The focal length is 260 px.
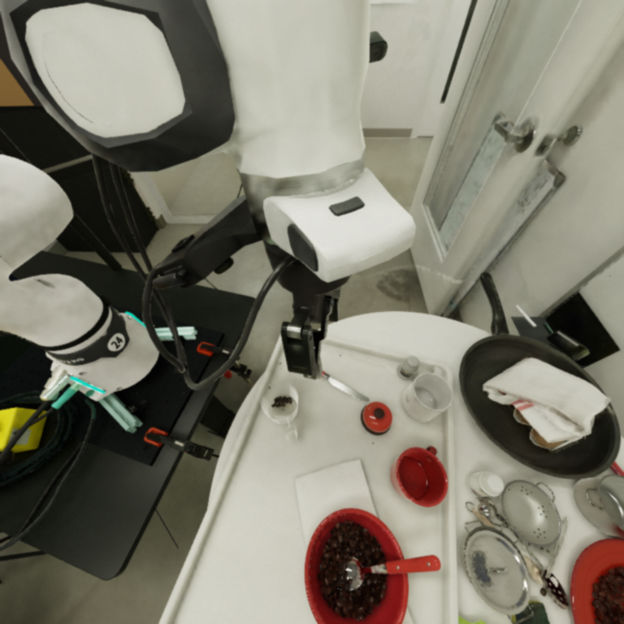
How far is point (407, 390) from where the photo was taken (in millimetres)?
588

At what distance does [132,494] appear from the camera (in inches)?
18.86

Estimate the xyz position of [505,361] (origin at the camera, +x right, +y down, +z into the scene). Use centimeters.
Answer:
(50.6, 13.1, 68.0)

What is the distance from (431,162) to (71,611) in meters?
2.671

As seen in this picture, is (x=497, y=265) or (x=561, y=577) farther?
(x=497, y=265)

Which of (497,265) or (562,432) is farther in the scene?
(497,265)

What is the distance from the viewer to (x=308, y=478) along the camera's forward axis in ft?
1.751

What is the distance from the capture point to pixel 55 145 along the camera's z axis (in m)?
1.393

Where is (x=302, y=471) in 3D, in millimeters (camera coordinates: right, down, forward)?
(-20, 334, 544)

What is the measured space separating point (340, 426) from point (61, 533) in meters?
0.531

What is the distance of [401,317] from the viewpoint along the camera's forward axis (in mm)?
772

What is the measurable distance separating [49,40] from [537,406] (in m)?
0.772

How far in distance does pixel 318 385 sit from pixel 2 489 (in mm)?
637

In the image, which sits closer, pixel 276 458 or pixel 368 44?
pixel 368 44

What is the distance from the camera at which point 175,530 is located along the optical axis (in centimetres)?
105.7

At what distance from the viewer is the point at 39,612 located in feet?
3.059

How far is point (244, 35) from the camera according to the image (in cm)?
11.1
